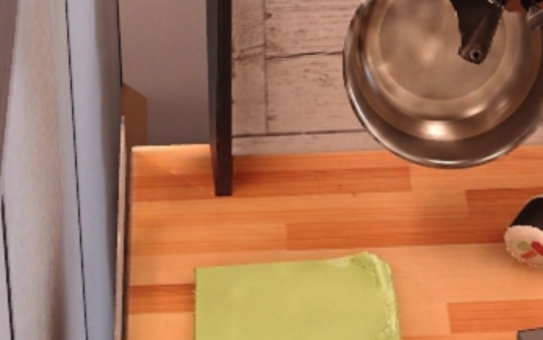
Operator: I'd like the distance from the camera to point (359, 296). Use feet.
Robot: 5.4 ft, roughly.
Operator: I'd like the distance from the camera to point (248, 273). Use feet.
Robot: 5.5 ft, roughly.
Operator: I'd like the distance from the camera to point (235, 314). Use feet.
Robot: 5.4 ft, roughly.
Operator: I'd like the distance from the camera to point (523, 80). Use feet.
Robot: 5.5 ft, roughly.
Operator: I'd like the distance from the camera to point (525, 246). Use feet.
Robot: 5.5 ft, roughly.
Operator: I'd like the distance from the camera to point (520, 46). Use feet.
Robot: 5.5 ft, roughly.
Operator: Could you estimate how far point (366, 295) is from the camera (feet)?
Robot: The depth is 5.4 ft.
